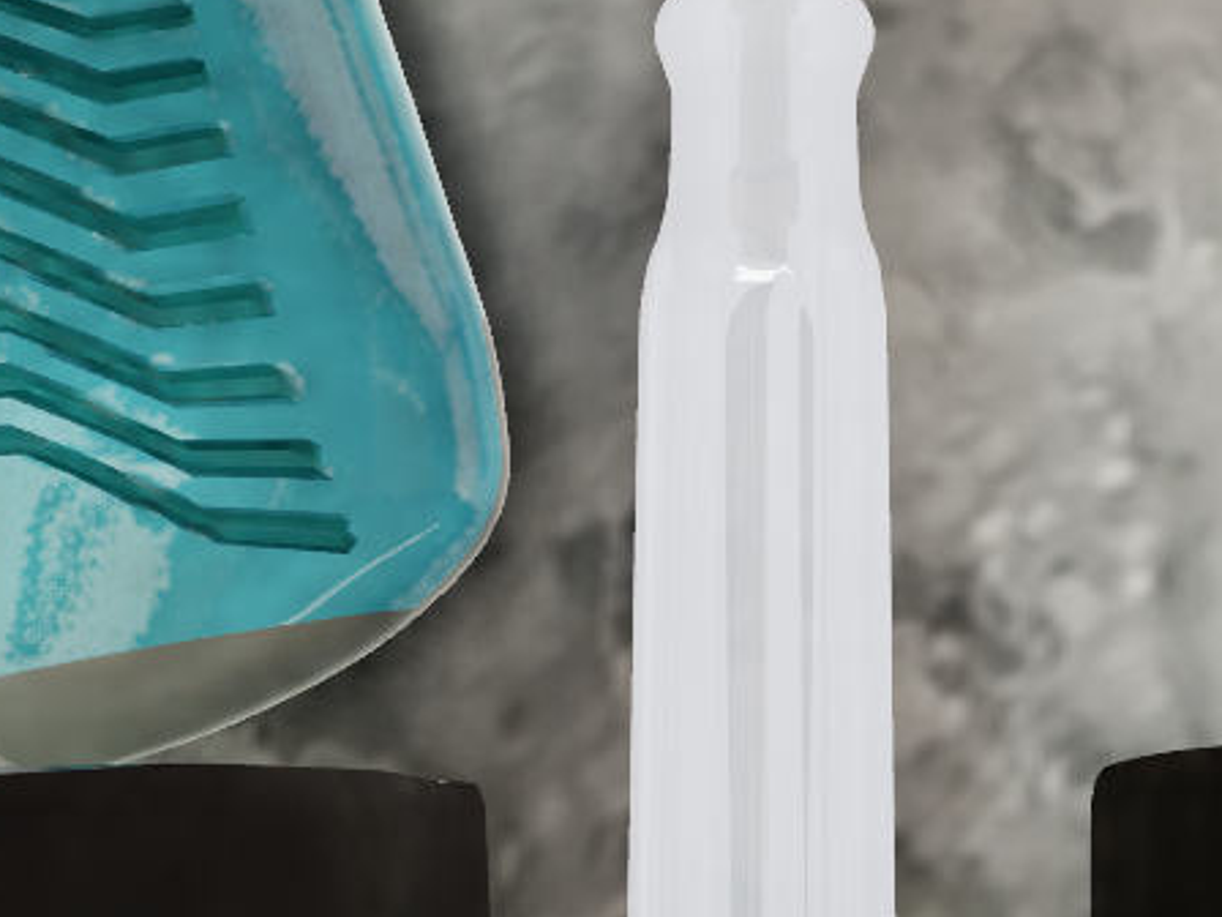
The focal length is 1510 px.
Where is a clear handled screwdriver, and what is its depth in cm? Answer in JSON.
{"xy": [721, 350], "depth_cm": 8.9}
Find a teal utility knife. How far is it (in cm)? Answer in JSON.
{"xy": [129, 23], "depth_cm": 9.3}
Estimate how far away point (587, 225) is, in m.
0.105
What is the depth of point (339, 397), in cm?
8.5
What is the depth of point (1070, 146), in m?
0.106
